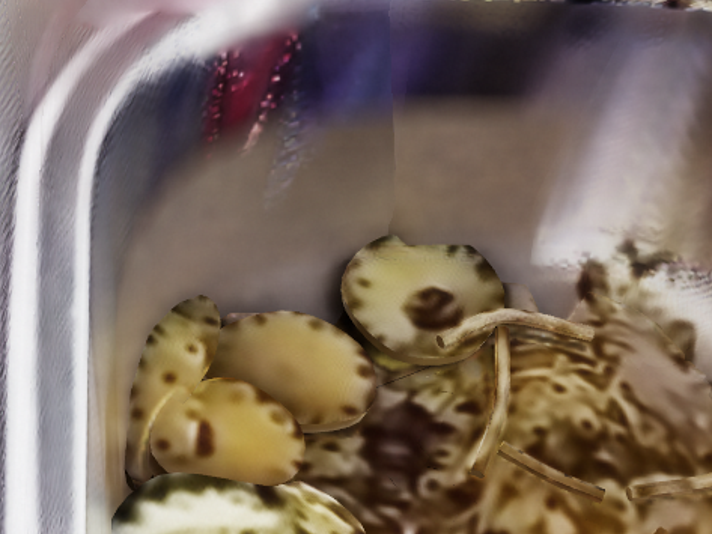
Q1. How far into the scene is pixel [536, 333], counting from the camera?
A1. 68.3 centimeters

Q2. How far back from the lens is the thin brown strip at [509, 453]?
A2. 63.3 centimeters

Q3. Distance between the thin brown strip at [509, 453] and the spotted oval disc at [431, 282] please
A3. 8.5 centimeters

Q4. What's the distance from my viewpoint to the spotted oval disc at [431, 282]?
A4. 67.9 centimeters

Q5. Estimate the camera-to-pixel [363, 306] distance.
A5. 66.7 centimeters

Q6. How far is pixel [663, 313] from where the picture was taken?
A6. 69.9 centimeters

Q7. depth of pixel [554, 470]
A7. 63.3 centimeters

